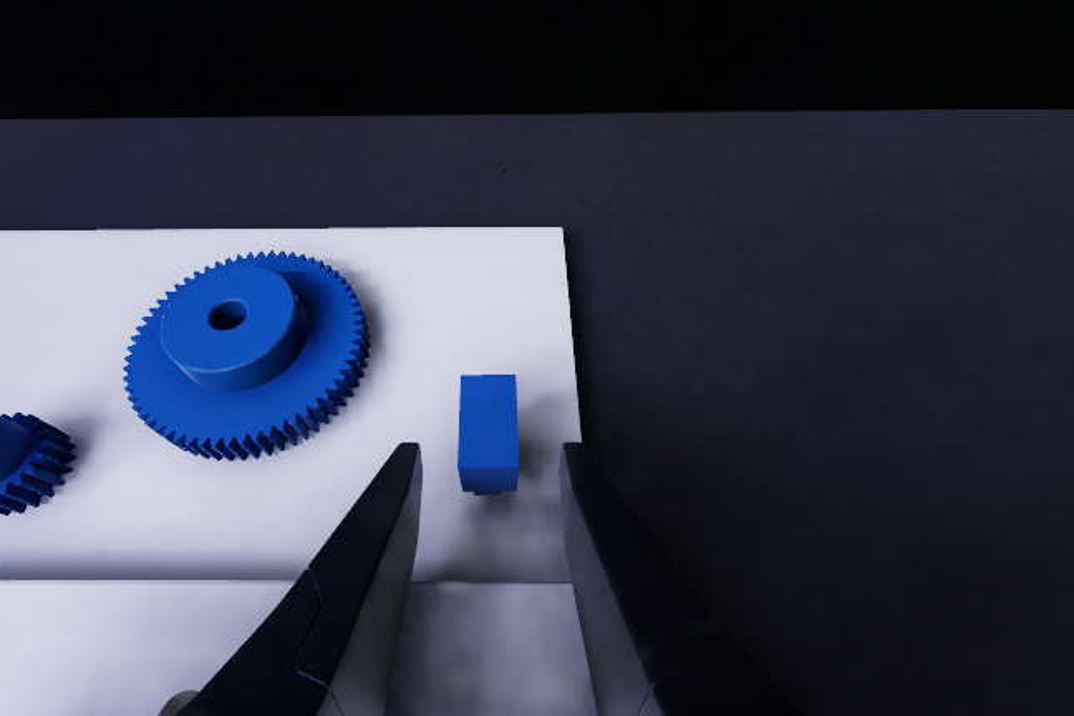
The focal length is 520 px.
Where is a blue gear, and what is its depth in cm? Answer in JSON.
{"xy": [12, 446], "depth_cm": 11.8}
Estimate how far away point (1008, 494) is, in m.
0.131
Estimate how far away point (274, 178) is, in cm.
19.8
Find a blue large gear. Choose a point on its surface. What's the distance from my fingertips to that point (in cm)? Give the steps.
Where the fingertips would meet: pixel (490, 458), depth ~ 11.3 cm
Blue large gear: pixel (247, 382), depth ~ 12.8 cm
Forward = object depth - fingertip depth = 12.8 - 11.3 = 1.5 cm
Right of the fingertips ~ -6.0 cm
Down from the fingertips ~ -1.6 cm
Distance = sqrt(forward**2 + right**2 + down**2) = sqrt(1.5**2 + (-6.0)**2 + (-1.6)**2) = 6.4 cm
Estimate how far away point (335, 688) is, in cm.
6.6
